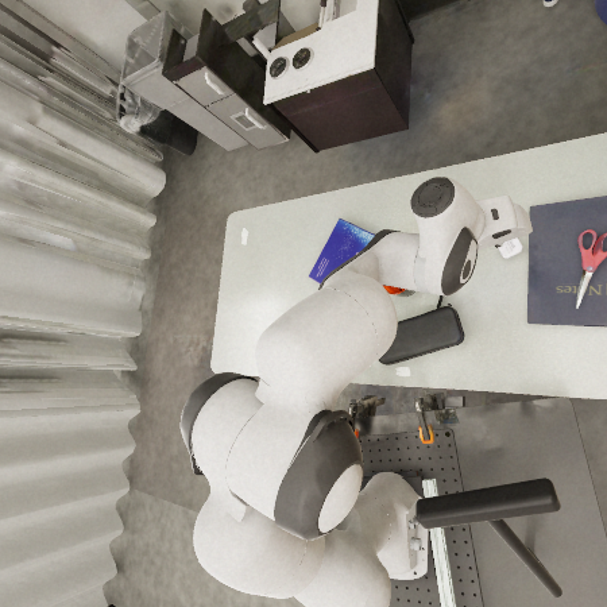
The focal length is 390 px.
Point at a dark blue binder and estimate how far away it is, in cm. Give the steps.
Location: (553, 277)
Opposite edges: (599, 197), (599, 326)
Apparent span = 326 − 197 = 129 px
Physical span ≈ 28.9 cm
Distance = focal length × physical span / apparent span = 390 × 28.9 / 129 = 87.4 cm
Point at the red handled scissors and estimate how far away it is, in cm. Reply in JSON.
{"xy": [600, 256], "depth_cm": 83.3}
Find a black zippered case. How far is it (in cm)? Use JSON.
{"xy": [440, 324], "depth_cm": 95.1}
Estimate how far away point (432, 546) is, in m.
0.85
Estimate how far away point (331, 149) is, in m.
2.21
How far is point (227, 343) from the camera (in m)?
1.35
